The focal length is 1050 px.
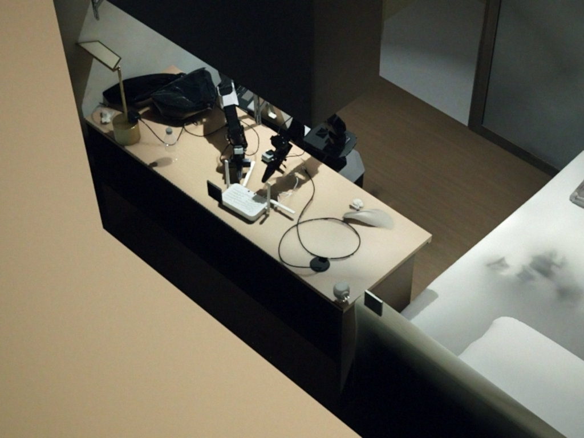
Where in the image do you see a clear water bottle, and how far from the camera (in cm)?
(173, 154), 476.9 cm

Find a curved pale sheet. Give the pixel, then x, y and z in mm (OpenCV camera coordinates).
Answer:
[367,218], at (323, -4, 4514)

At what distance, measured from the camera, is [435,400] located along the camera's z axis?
408.9cm

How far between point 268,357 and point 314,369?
0.749 feet

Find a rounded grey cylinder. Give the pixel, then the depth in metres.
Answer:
(340, 288), 4.180 metres

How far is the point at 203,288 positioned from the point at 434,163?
151.3 centimetres

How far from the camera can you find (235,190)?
463.0cm

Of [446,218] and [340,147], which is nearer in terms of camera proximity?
[340,147]

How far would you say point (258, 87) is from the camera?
3.735 meters

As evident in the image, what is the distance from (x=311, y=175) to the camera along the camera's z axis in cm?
473.8

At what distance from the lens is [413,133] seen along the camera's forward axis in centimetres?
602.9

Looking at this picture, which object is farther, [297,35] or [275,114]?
[275,114]

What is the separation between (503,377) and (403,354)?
0.412m

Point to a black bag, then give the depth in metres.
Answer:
[181, 93], 4.973 metres

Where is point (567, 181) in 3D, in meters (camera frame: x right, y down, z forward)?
(1.322, -0.179, 5.058)

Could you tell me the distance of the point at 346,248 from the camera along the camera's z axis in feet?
14.551

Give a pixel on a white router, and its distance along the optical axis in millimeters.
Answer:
[238, 193], 4620 millimeters

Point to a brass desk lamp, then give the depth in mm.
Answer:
(125, 130), 4825 mm

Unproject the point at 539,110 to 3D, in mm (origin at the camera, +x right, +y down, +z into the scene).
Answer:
(1310, -574, 5575)

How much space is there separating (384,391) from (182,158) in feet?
4.623

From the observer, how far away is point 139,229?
218.70 inches

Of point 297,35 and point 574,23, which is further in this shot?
point 574,23

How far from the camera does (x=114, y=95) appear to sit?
502.7cm
